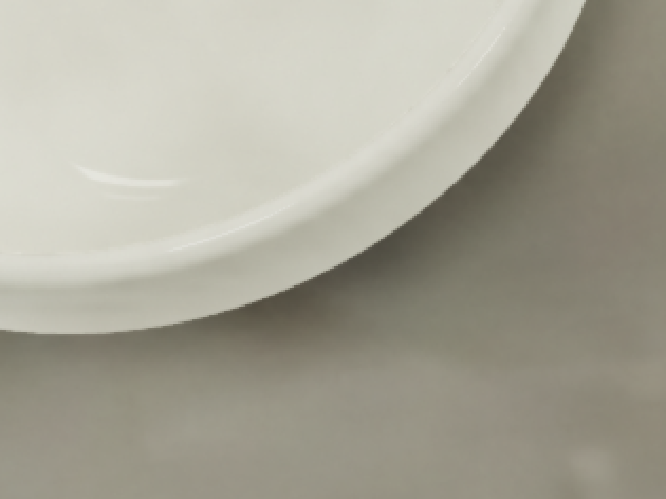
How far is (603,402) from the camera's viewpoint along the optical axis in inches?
9.83

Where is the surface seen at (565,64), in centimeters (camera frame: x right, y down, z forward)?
(3.2, -2.5, 27.1)

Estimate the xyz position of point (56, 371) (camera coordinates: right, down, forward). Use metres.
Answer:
(-0.038, 0.017, 0.265)

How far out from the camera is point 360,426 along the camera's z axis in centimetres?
25.4

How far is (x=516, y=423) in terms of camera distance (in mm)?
250

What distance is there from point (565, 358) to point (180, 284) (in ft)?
0.205

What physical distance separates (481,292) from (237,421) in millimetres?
37

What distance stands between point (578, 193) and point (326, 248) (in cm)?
5.8

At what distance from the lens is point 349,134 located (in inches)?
10.24

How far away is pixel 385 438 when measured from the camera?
0.829 ft

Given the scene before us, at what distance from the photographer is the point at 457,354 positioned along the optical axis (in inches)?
10.07

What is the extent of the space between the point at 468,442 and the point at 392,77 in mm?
51

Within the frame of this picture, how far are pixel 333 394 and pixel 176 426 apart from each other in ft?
0.071

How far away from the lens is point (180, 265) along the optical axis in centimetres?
21.1

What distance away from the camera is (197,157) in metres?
0.267

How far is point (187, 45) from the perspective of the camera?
27.5cm

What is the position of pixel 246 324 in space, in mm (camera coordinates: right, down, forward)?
(-12, 10, 263)
